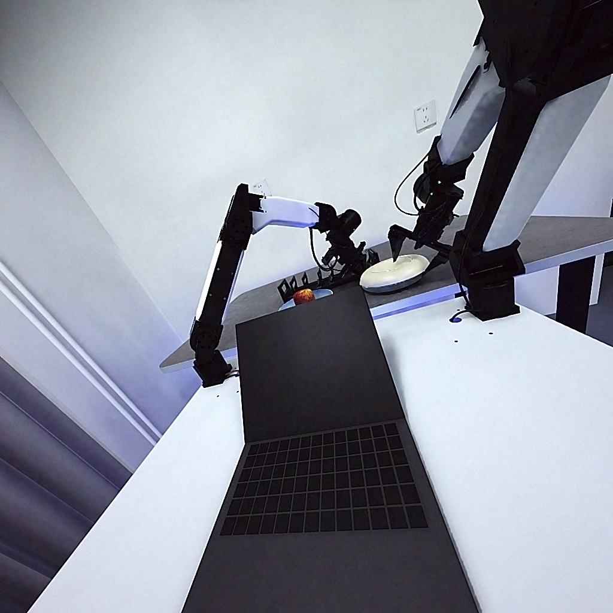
distance from camera to the cream plate at (400, 272) = 53.3 centimetres
farther one between the point at (189, 37) and the point at (285, 580) = the point at (189, 37)
depth to the point at (132, 92) = 103.7 centimetres
depth reading for the point at (228, 282) = 47.2 centimetres
the point at (437, 29) z-depth = 83.3 centimetres
est. distance the point at (189, 37) to the cream plate at (400, 272) = 142.2 centimetres
